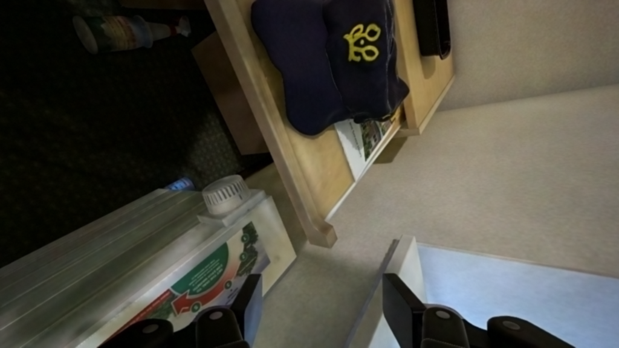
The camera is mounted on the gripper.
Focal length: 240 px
Which has more distance from the camera: the bottle at (136, 27) or the black tray at (432, 22)? Tell me briefly.
The bottle, by depth.
What's the depth of point (133, 196) in this frame? Tell me briefly.
The depth is 0.739 m.
Point (6, 291) — depth? Tell me briefly.
I'd say 0.341 m.
Which is further into the scene, point (258, 242) or point (225, 51)? Tell me briefly.
point (225, 51)
How far is the bottle at (136, 27) away from the black tray at (432, 22)? Tell me briefly.
Somewhere around 0.775 m.
From this vantage point, how far off is point (597, 99)? Tell me briefly.
Approximately 0.627 m.
farther from camera: point (17, 213) than point (373, 9)? Answer yes or no.
yes
